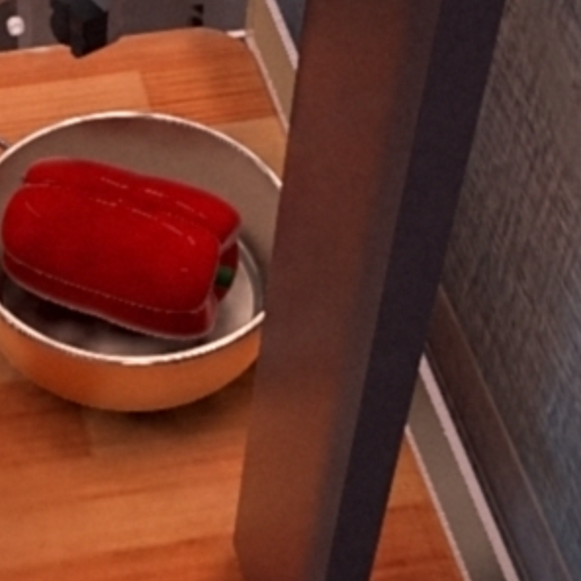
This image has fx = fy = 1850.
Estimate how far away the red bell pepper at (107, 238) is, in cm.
54.5
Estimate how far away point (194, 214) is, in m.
0.540
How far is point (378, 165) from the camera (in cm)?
33.6
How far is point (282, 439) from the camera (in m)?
0.438
